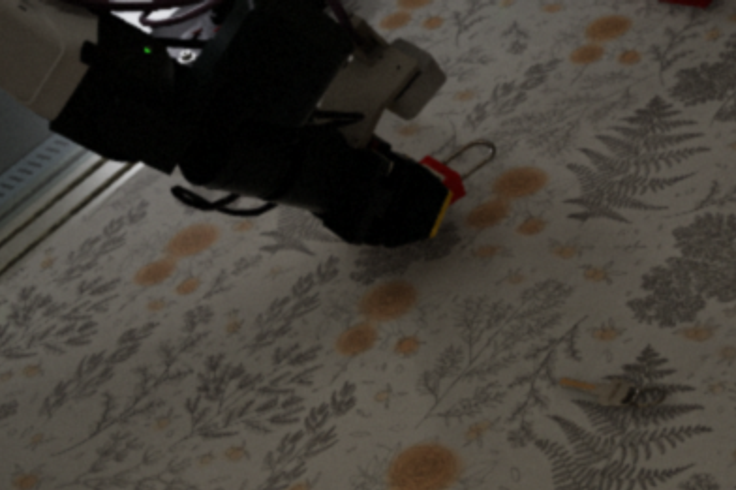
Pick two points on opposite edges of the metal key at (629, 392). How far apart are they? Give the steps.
True size ≈ 5.3 cm
Endpoints: (578, 392), (664, 392)
Size in pixels = 664 - 578 = 86 px
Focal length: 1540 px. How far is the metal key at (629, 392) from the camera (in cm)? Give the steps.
Distance = focal length * true size / size in pixels = 1540 * 5.3 / 86 = 94.9 cm
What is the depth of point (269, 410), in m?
1.006
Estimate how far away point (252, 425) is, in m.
0.998
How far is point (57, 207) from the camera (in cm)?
125.4
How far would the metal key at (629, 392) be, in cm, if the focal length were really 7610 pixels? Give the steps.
Distance = focal length * true size / size in pixels = 7610 * 5.3 / 86 = 469.0 cm
